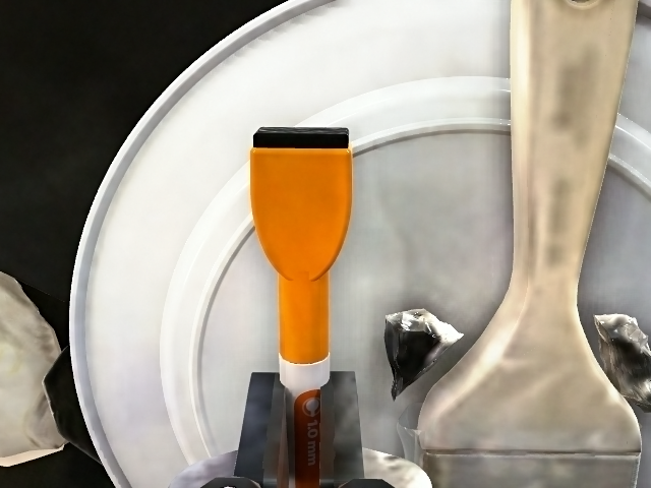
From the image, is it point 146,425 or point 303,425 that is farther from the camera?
point 146,425

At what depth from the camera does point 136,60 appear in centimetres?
23.3

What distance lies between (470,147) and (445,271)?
0.03 metres

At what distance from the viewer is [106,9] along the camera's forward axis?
0.23 m

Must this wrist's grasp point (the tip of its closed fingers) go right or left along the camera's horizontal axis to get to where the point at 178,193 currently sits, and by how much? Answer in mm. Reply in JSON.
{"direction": "left", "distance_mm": 29}

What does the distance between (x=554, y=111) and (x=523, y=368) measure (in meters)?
0.06

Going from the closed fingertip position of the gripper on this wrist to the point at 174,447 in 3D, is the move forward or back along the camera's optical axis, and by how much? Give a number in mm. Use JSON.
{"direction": "forward", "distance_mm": 28}

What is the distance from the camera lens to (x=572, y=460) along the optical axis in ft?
0.51

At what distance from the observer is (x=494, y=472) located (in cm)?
15.8

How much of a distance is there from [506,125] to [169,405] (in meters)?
0.10

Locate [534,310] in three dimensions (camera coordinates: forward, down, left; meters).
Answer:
(0.145, 0.014, -0.044)

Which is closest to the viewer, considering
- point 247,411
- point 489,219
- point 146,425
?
point 247,411

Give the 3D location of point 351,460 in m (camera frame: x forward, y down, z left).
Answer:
(0.118, 0.037, -0.004)

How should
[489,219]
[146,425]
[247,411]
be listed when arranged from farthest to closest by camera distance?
[146,425] → [489,219] → [247,411]

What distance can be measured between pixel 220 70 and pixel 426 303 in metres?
0.07

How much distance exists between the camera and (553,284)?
14.3 centimetres

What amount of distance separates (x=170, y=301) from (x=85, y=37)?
0.375ft

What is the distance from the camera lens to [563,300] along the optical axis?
0.474 feet

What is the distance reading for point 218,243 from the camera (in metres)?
0.16

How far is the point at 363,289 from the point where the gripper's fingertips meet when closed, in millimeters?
31

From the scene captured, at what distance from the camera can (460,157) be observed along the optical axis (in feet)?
0.49

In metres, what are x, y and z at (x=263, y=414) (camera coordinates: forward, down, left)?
(0.131, 0.032, 0.012)

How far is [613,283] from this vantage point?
0.515 feet

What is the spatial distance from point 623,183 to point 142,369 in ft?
0.40

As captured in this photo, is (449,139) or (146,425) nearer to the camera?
(449,139)

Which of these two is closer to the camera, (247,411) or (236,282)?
(247,411)

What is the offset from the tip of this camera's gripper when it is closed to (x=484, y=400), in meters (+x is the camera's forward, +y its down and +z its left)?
(0.001, -0.003, -0.039)
